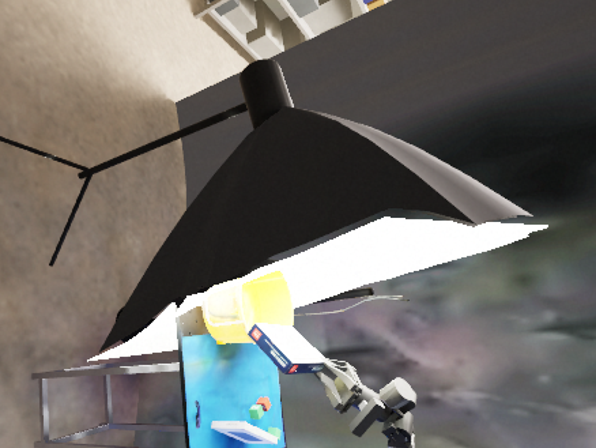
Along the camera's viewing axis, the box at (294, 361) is 933 millimetres out.
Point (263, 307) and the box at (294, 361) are 404 millimetres apart.
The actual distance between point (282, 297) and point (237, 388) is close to 300 millimetres.
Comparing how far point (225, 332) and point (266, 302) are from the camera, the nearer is point (225, 332).
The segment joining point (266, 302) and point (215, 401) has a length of 348 millimetres.
